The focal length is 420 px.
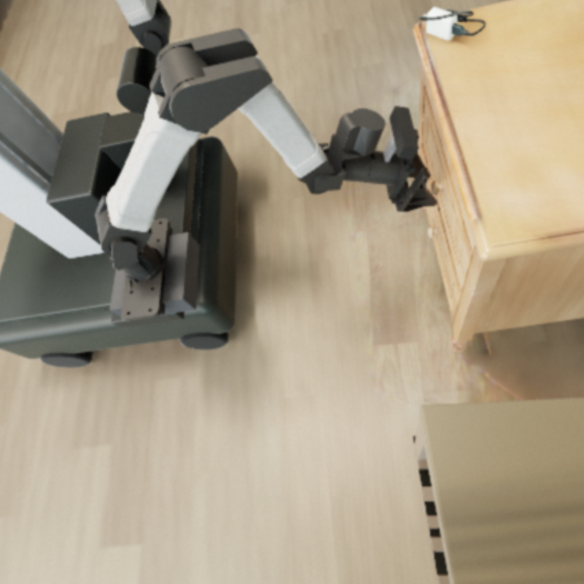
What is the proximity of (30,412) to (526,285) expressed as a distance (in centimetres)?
129.8

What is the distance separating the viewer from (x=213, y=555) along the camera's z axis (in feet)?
3.138

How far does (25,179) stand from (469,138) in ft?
2.600

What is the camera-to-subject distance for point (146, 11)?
0.858 meters

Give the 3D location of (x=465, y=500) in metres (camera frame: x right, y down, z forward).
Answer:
(0.195, 0.235, 0.455)

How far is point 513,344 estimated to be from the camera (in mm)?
977

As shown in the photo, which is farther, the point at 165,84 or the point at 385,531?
the point at 385,531

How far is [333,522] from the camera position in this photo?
92.0 cm

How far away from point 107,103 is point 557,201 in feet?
5.741

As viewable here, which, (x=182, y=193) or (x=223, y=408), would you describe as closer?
(x=182, y=193)

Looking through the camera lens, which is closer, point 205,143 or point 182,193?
point 182,193

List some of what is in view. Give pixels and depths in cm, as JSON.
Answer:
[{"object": "light brown wooden furniture", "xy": [448, 213], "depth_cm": 78.9}]

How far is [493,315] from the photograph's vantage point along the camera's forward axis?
31.86 inches

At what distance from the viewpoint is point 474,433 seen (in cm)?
48.0

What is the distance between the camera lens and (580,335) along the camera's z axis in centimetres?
94.5

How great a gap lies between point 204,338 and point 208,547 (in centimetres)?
47.6

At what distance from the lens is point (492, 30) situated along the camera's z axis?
0.705m

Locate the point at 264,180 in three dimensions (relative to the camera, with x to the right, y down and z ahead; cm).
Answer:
(-8.4, -36.3, 138.8)
